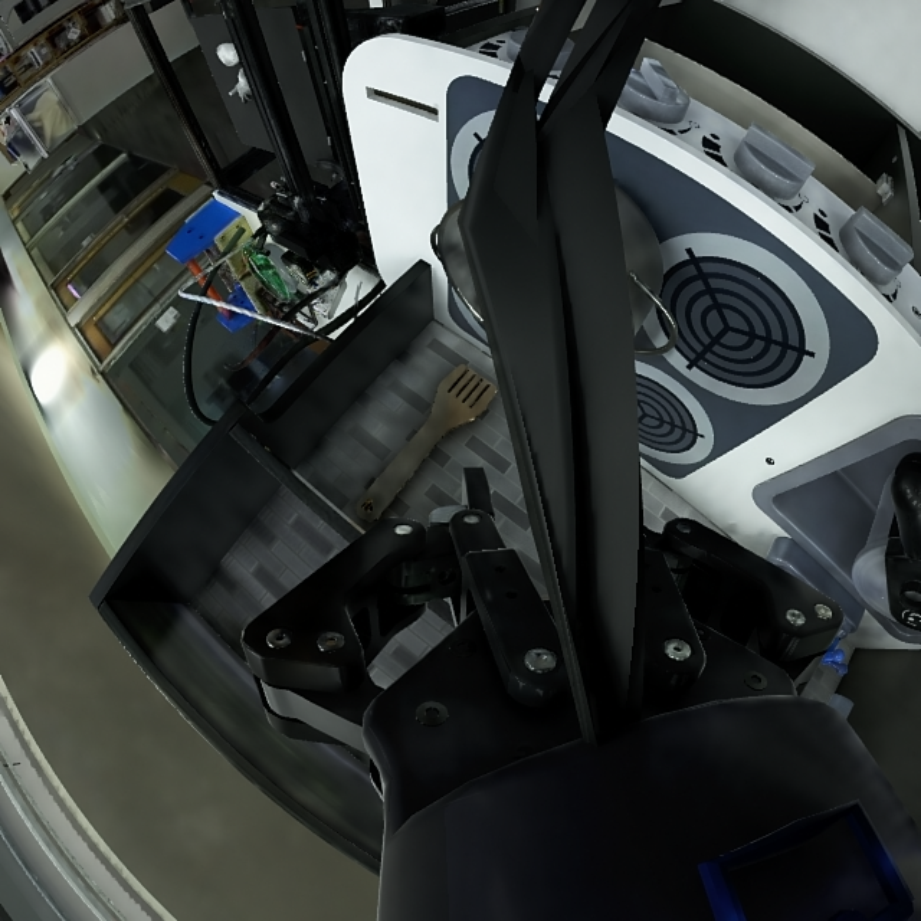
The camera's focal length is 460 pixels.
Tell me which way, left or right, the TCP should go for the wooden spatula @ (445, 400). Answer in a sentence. The side of the gripper that the wooden spatula @ (445, 400) is on is the left.
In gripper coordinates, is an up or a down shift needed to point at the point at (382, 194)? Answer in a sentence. For pointing at the point at (382, 194), the required vertical shift in the end effector's frame is up.
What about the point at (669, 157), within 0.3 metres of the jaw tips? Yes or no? yes
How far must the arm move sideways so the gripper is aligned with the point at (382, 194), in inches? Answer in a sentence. The lateral shift required before the jaws line up with the point at (382, 194) is 3.1 inches to the left.
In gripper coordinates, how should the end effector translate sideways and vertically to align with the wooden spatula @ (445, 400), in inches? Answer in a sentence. The alignment correction needed for the wooden spatula @ (445, 400) in the tool frame is 1.2 inches to the left and 1.0 inches down.
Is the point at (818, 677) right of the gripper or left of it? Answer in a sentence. To bring the tool in line with the point at (818, 677), nudge it right.
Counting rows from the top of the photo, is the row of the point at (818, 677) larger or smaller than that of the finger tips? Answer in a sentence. The row number is larger for the point at (818, 677).
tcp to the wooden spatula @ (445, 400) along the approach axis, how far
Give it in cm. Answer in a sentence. The wooden spatula @ (445, 400) lies ahead of the gripper tips, along the gripper axis, by 24.4 centimetres.
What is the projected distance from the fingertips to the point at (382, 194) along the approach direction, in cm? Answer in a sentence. In the pointing direction, the distance still to close between the jaws and the point at (382, 194) is 22.3 centimetres.
